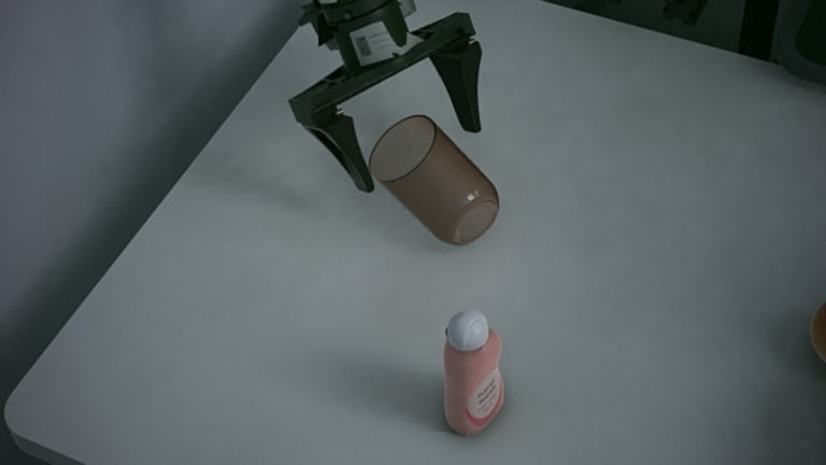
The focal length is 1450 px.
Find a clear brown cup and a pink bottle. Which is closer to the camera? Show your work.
Clear brown cup: at (446, 198), depth ~ 113.2 cm
Pink bottle: at (466, 348), depth ~ 98.3 cm
Comparison: 98.3 < 113.2
Closer to the camera: pink bottle
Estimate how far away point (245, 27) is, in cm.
144.1
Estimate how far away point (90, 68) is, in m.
1.231
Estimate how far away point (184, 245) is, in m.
1.194
